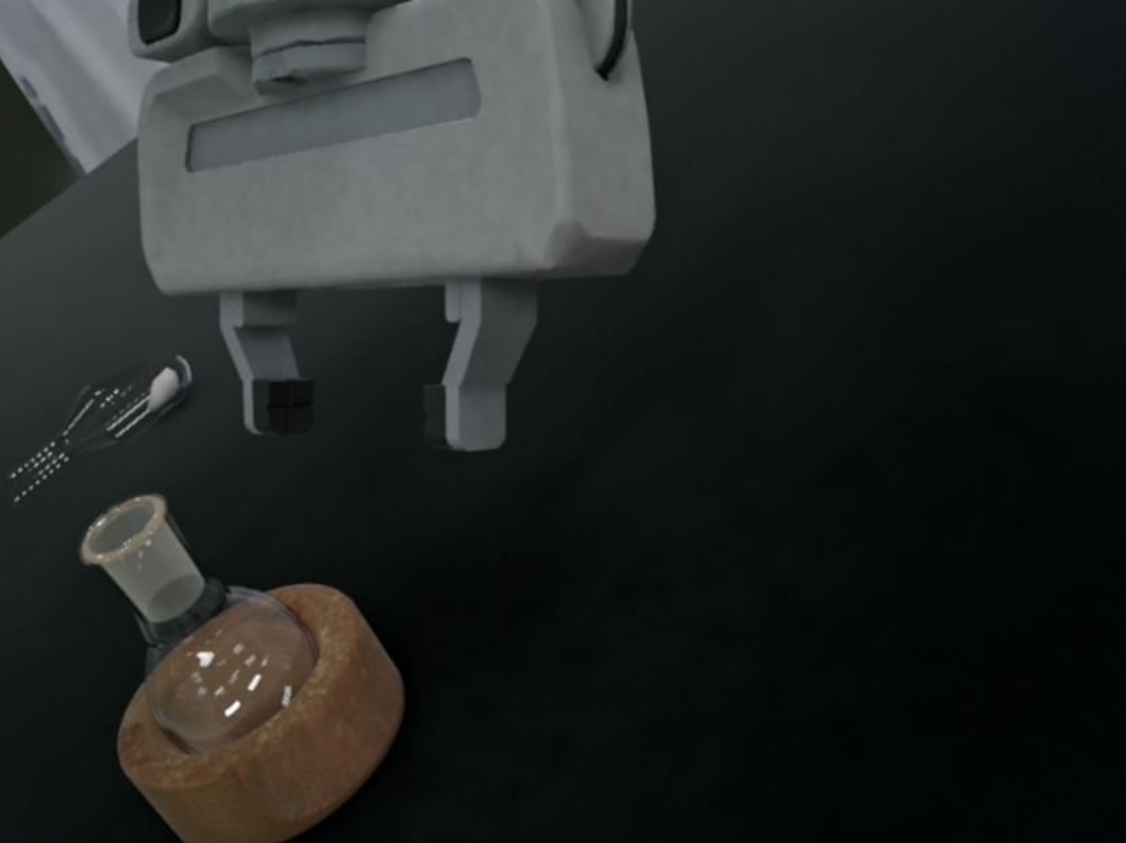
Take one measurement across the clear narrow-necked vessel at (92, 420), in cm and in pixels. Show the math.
Actual span ≈ 3.0 cm
Edge pixels: (78, 394), (107, 448)
Apparent span = √((107 - 78)² + (448 - 394)²) = 61 px
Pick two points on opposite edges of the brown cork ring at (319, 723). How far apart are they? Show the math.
Actual span ≈ 7.5 cm
Edge pixels: (155, 808), (379, 643)
Apparent span = √((379 - 155)² + (808 - 643)²) = 278 px
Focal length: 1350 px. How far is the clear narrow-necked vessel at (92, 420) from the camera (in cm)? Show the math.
Depth = focal length · actual span / apparent span = 1350 · 3.0 / 61 = 66.4 cm
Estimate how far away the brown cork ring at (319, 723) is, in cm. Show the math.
Depth = focal length · actual span / apparent span = 1350 · 7.5 / 278 = 36.4 cm
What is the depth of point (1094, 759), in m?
0.269
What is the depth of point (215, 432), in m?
0.621
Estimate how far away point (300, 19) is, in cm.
37.2
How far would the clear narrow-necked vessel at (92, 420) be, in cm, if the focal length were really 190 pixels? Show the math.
Depth = focal length · actual span / apparent span = 190 · 3.0 / 61 = 9.3 cm
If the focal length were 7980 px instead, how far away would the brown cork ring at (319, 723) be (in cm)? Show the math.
Depth = focal length · actual span / apparent span = 7980 · 7.5 / 278 = 215.3 cm
